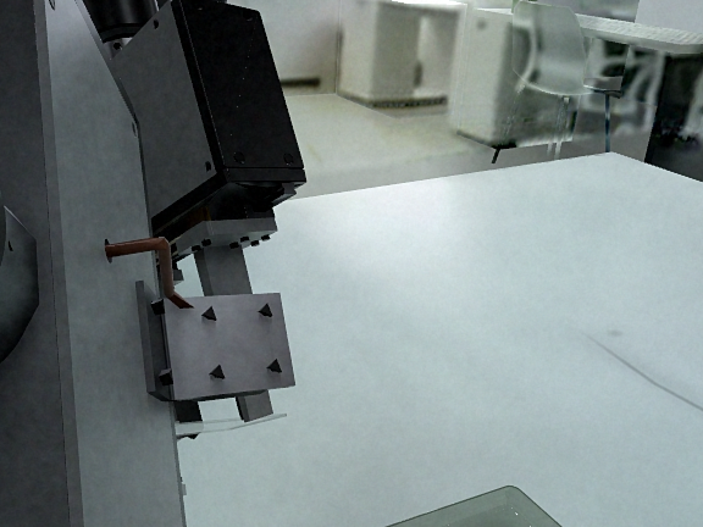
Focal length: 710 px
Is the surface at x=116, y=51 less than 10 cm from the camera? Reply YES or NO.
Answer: NO
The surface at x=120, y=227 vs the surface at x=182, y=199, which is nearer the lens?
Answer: the surface at x=120, y=227
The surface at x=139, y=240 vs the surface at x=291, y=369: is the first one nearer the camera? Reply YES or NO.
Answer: YES
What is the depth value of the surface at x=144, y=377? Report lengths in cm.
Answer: 16.3 cm
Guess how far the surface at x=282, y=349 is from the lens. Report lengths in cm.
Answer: 19.7 cm
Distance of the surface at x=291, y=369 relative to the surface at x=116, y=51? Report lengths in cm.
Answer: 21.4 cm
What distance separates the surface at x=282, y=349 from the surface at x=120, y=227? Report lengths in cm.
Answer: 5.7 cm
